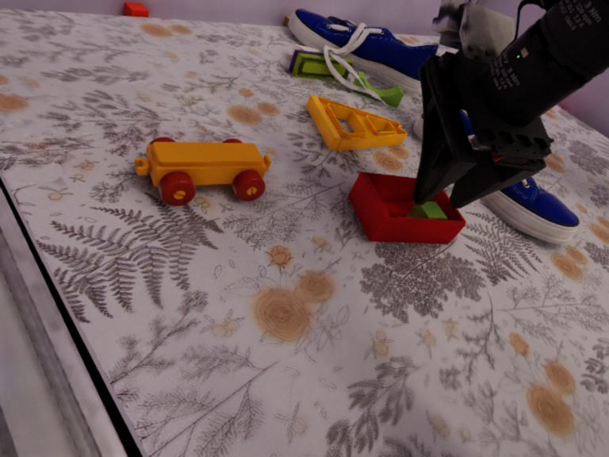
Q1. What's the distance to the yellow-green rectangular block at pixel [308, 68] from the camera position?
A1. 59.2 centimeters

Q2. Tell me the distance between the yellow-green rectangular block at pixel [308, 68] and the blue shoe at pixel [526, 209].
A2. 34.8 centimeters

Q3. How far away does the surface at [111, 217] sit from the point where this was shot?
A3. 30.6 centimeters

